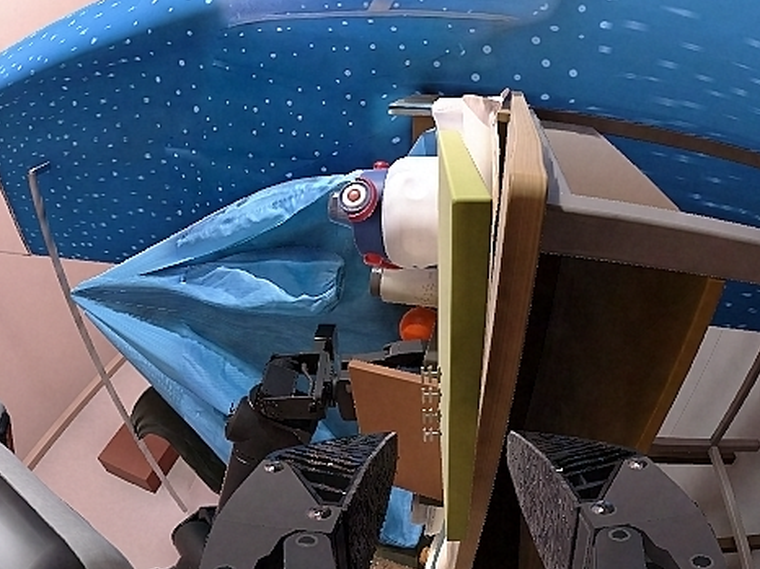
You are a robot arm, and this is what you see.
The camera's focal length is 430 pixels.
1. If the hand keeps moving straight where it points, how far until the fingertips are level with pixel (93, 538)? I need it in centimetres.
9.5 centimetres
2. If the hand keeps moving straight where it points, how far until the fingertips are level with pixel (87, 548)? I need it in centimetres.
7.8 centimetres
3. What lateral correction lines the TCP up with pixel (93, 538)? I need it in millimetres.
298 millimetres to the left
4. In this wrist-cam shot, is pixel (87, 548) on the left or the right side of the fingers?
left
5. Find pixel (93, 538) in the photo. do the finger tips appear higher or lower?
higher
